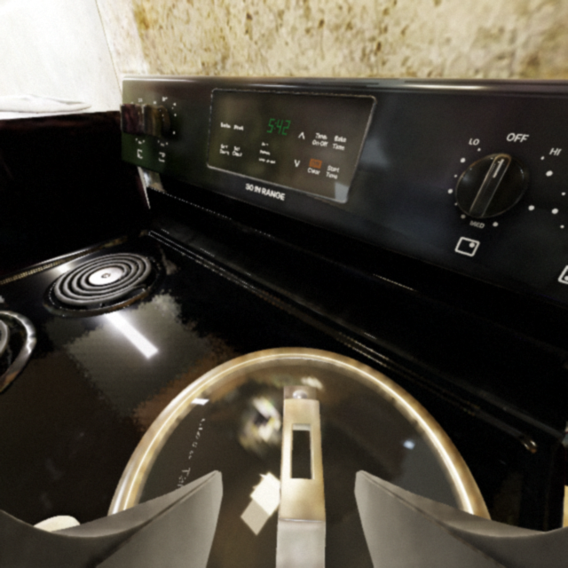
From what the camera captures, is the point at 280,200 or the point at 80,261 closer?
the point at 280,200

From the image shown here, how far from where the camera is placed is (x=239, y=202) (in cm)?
50.0

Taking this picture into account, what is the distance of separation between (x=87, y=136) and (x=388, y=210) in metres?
0.600

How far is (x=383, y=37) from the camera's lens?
11.98 inches

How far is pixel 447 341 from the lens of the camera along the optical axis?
0.321 m

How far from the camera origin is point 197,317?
0.426 meters

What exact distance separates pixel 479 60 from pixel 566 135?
0.411 feet

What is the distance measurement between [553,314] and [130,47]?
0.818m

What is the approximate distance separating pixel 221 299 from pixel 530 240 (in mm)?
380

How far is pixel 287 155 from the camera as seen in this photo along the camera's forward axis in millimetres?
334

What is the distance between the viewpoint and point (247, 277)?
497 millimetres

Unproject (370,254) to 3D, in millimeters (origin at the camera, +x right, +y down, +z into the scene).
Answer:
(114, -39, 376)

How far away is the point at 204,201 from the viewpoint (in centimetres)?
54.4

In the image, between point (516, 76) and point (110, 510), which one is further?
point (516, 76)

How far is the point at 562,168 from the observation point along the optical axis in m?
0.202

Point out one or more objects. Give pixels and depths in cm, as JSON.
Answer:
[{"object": "stove knob", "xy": [158, 122], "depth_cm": 45.1}]

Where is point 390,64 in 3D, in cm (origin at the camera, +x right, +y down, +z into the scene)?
(11.6, -23.8, 31.1)

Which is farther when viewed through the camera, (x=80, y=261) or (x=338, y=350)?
(x=80, y=261)
